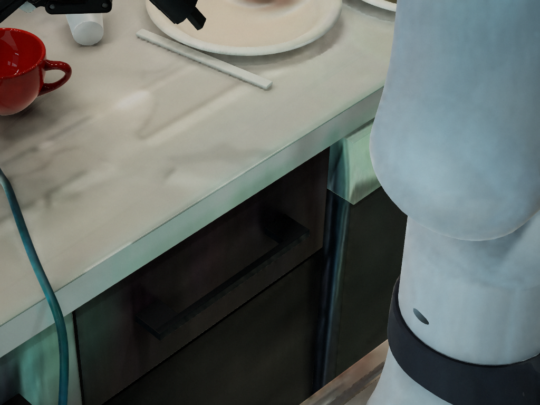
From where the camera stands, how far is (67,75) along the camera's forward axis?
50.90 inches

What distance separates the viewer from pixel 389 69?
66.1cm

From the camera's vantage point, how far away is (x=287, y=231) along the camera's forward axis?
4.426 ft

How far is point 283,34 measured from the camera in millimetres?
1436

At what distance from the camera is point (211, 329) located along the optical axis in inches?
54.11

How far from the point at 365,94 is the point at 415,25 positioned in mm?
714

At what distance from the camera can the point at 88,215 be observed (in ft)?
3.93

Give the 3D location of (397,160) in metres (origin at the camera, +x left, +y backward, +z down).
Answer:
(-0.064, -0.639, -0.021)

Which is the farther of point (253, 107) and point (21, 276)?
point (253, 107)

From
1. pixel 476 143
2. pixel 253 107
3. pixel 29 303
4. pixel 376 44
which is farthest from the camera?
pixel 376 44

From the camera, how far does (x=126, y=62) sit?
4.557ft

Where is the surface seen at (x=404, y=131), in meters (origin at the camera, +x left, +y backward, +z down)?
(-0.067, -0.631, -0.035)

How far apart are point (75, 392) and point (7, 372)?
0.363ft

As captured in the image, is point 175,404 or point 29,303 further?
point 175,404

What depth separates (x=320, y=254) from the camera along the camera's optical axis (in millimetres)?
1475

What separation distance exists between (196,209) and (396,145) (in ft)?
1.97

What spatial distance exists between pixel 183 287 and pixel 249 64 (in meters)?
0.27
